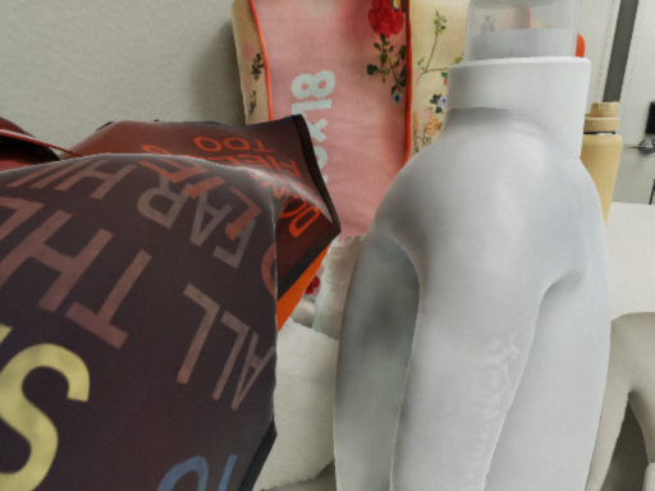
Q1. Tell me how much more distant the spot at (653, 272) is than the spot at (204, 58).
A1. 13 centimetres

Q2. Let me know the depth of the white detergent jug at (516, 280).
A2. 12 centimetres

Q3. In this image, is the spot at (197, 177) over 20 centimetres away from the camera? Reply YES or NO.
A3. NO

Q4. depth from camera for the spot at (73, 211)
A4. 11 centimetres

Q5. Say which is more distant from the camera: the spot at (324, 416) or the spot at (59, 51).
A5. the spot at (59, 51)

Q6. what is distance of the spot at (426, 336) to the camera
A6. 13 centimetres

